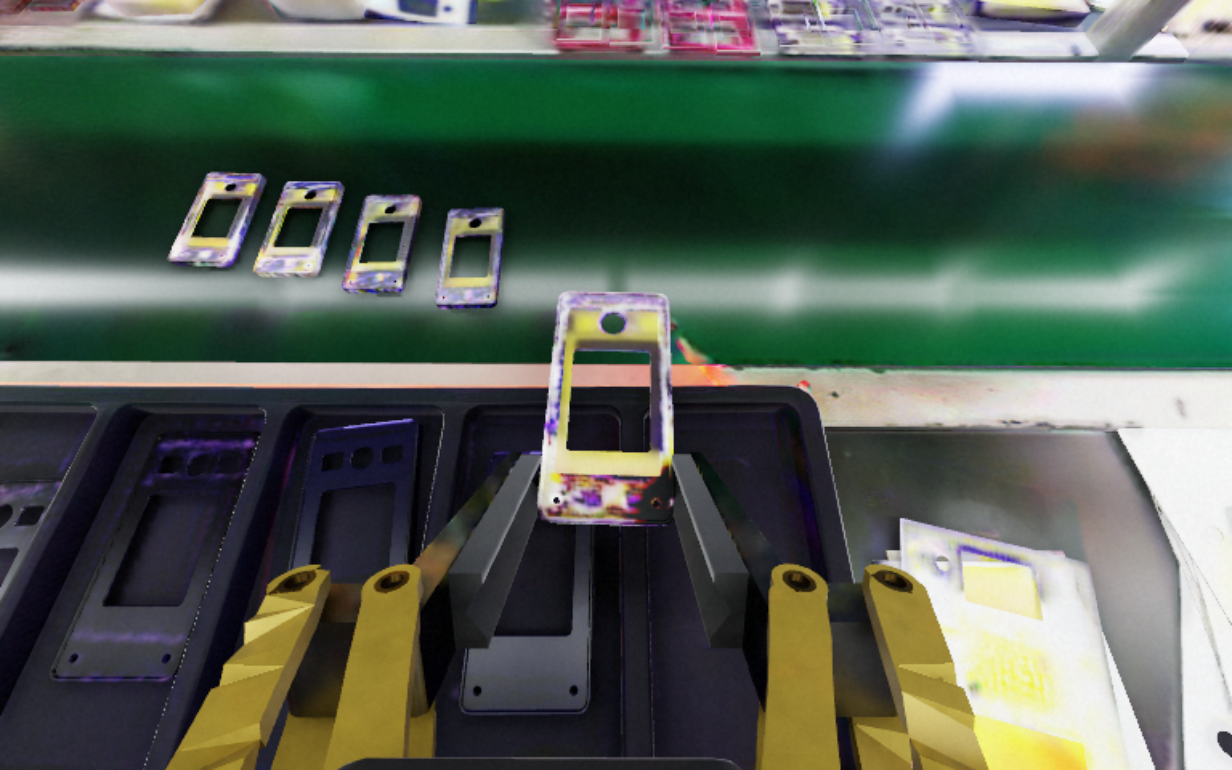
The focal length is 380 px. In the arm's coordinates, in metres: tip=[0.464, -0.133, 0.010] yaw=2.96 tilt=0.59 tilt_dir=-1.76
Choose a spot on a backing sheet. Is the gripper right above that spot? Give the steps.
Backing sheet: at (1054, 687)
Going straight down, the gripper lands at: (607, 485)
Gap right in the image ≈ 0.259 m
Gap up in the image ≈ -0.105 m
Image right, in the arm's axes = (cos(yaw), sin(yaw)) = (cos(2.96), sin(2.96)) = (-0.984, 0.181)
Image up, in the arm's axes = (-sin(yaw), cos(yaw)) = (-0.181, -0.984)
Move = gap right · image right + gap up · image up = 0.259 · (-0.984, 0.181) + (-0.105) · (-0.181, -0.984) = (-0.236, 0.150) m
Goal = tip + move = (0.464, -0.133) + (-0.236, 0.150) = (0.228, 0.017) m
Distance to move = √((-0.236)² + 0.150²) = 0.280 m
Lined up (within 0.02 m)? 0.280 ≥ 0.02, so no
